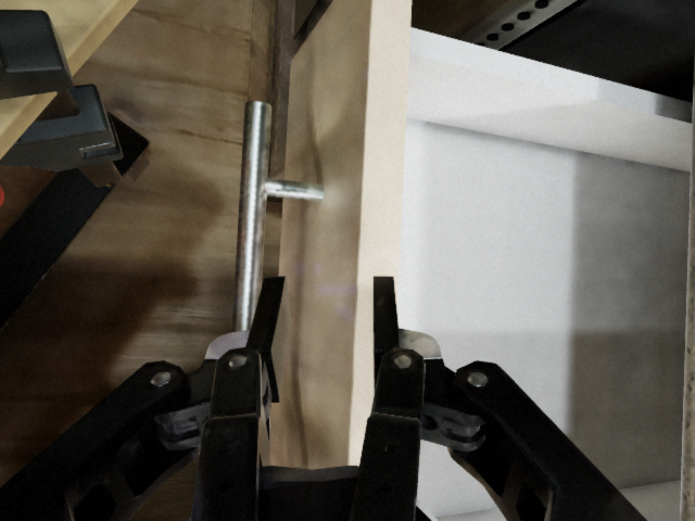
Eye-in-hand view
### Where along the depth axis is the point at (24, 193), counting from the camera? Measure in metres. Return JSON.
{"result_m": 0.874}

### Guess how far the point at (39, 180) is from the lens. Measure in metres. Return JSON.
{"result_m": 0.882}

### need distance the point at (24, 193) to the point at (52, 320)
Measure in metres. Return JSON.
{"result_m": 0.218}

